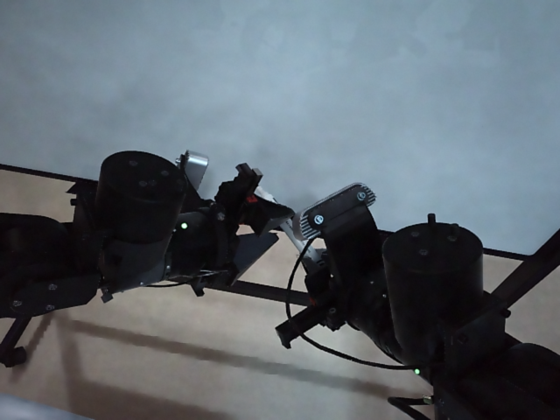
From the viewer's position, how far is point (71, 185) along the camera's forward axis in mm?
1642

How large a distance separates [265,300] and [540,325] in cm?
87.1

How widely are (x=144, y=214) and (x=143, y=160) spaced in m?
0.049

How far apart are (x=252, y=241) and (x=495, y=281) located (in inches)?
47.29

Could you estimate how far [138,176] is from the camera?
0.945ft

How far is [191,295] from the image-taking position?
1345 mm

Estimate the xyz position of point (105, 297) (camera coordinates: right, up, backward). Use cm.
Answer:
(-14.5, -7.3, -33.4)

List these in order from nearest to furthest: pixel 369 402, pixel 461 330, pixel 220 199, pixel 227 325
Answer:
pixel 461 330
pixel 220 199
pixel 369 402
pixel 227 325

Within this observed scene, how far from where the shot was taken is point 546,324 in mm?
1271

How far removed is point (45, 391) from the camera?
3.835ft

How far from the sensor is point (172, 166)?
0.314m

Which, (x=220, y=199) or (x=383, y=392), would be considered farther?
(x=383, y=392)

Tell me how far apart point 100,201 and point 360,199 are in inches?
8.05

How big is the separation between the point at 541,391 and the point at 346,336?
1.078 m

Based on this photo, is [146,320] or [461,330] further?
[146,320]

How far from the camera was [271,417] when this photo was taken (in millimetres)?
1121

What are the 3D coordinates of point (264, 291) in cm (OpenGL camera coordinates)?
(-3.8, -20.3, -99.9)

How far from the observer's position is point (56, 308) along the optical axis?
0.298 m

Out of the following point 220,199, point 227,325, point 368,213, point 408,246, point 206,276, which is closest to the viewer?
point 408,246

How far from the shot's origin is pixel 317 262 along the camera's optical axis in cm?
43.5

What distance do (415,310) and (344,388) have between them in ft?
3.340

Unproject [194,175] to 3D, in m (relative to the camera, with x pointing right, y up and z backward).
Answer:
(-0.091, 0.037, -0.431)
